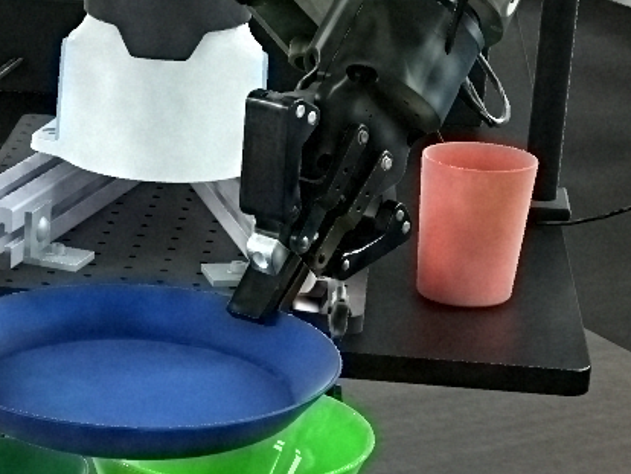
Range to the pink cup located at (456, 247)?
Maybe 177 centimeters.
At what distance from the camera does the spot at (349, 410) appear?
Approximately 140 centimeters.
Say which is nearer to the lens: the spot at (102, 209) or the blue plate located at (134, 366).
The blue plate located at (134, 366), it seems.
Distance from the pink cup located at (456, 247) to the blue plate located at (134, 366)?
Roughly 63 centimeters.
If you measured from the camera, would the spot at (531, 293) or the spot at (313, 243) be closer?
Pretty sure it's the spot at (313, 243).
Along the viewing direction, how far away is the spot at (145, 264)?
178 centimeters or so.
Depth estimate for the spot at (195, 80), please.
Estimated at 176 centimeters.
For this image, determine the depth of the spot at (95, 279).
That's 174 centimeters.
